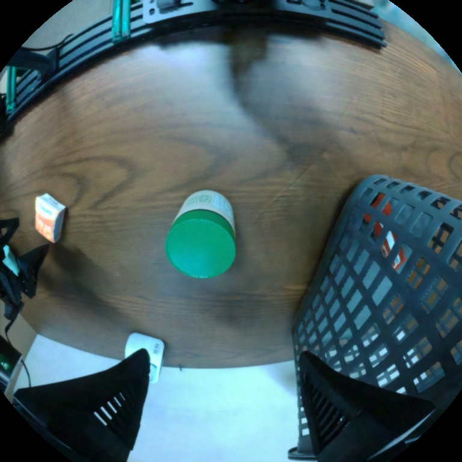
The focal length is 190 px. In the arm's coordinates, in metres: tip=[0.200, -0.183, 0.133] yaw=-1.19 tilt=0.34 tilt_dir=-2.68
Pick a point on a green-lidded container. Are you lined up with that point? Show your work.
Green-lidded container: at (227, 213)
Going straight down, the gripper lands at: (222, 263)
Offset right in the picture ≈ 0.004 m
Offset up in the picture ≈ 0.035 m
Picture right, in the arm's axes = (cos(yaw), sin(yaw)) = (cos(-1.19), sin(-1.19)) = (0.372, -0.928)
Picture up, in the arm's axes = (-sin(yaw), cos(yaw)) = (0.928, 0.372)
Move = offset right * picture right + offset up * picture up = 0.004 * (0.372, -0.928) + 0.035 * (0.928, 0.372) = (0.034, 0.009) m
New position = tip + move = (0.200, -0.183) + (0.034, 0.009) = (0.234, -0.174) m
Length of the move = sqrt(0.034^2 + 0.009^2) = 0.035 m
Lined up (within 0.02 m)? 0.035 >= 0.02, so no
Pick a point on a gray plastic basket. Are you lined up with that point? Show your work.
Gray plastic basket: at (341, 283)
Going straight down, the gripper lands at: (222, 263)
Offset right in the picture ≈ 0.138 m
Offset up in the picture ≈ -0.037 m
Picture right, in the arm's axes = (cos(yaw), sin(yaw)) = (cos(-1.19), sin(-1.19)) = (0.372, -0.928)
Picture up, in the arm's axes = (-sin(yaw), cos(yaw)) = (0.928, 0.372)
Move = offset right * picture right + offset up * picture up = 0.138 * (0.372, -0.928) + (-0.037) * (0.928, 0.372) = (0.017, -0.142) m
New position = tip + move = (0.200, -0.183) + (0.017, -0.142) = (0.217, -0.325) m
Length of the move = sqrt(0.017^2 + (-0.142)^2) = 0.143 m
Lined up (within 0.02 m)? 0.143 >= 0.02, so no
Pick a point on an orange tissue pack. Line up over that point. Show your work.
Orange tissue pack: at (49, 206)
Going straight down, the gripper lands at: (222, 263)
Offset right in the picture ≈ -0.271 m
Offset up in the picture ≈ 0.048 m
Picture right, in the arm's axes = (cos(yaw), sin(yaw)) = (cos(-1.19), sin(-1.19)) = (0.372, -0.928)
Picture up, in the arm's axes = (-sin(yaw), cos(yaw)) = (0.928, 0.372)
Move = offset right * picture right + offset up * picture up = -0.271 * (0.372, -0.928) + 0.048 * (0.928, 0.372) = (-0.056, 0.269) m
New position = tip + move = (0.200, -0.183) + (-0.056, 0.269) = (0.144, 0.086) m
Length of the move = sqrt((-0.056)^2 + 0.269^2) = 0.275 m
Lined up to begin with (within 0.02 m)? 0.275 >= 0.02, so no
